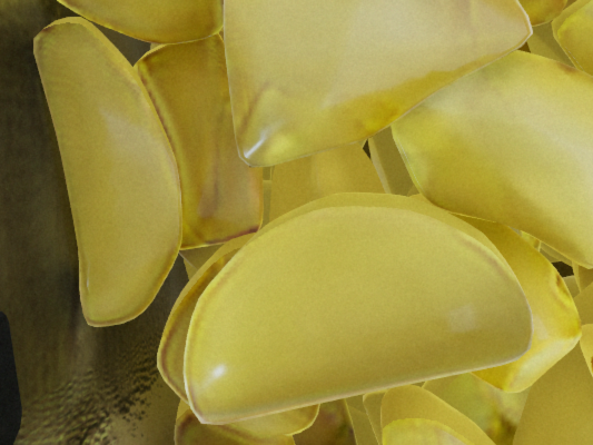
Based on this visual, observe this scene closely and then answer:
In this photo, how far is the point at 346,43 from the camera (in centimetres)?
9.4

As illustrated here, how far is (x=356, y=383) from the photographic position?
9.2cm

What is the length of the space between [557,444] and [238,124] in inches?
3.27

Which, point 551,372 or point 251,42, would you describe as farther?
point 551,372

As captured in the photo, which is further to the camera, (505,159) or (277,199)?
(277,199)

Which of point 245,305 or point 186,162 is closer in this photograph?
point 245,305

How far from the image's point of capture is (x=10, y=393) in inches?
2.78

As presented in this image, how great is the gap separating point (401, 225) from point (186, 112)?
4.8 centimetres

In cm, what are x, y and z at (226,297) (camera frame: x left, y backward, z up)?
(1.0, -9.1, -1.1)

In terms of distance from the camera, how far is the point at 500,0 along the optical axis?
0.323 ft

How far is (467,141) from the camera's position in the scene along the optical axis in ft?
0.330

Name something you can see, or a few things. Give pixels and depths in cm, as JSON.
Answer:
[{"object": "potato wedge", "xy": [384, 284], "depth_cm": 9.0}]

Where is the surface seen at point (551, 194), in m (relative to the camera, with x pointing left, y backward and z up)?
(-0.040, -0.098, 0.004)

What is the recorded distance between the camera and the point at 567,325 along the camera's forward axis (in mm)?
112

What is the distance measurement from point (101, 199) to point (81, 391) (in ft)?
0.108

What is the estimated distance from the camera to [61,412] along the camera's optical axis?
10.1cm

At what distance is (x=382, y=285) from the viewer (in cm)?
9.0

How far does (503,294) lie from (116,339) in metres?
0.075
